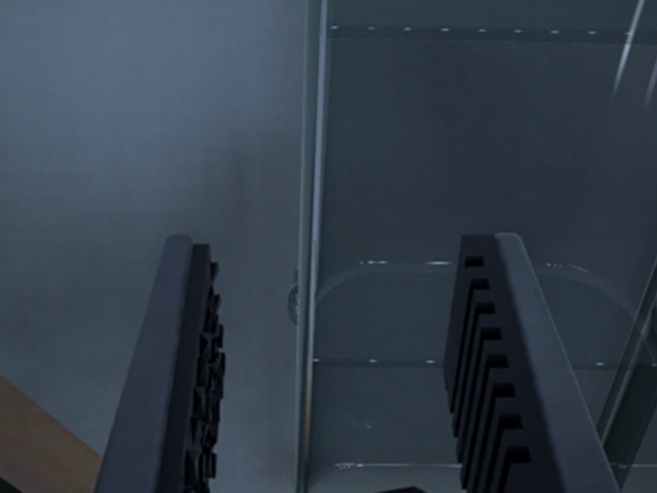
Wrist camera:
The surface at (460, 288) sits 11 centimetres from the camera.
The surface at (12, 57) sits 14 centimetres from the camera.
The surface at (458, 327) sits 11 centimetres from the camera.
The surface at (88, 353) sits 18 centimetres from the camera.
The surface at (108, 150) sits 15 centimetres from the camera.
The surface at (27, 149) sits 15 centimetres from the camera.
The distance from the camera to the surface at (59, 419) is 19 centimetres.
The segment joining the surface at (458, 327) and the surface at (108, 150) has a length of 7 centimetres.
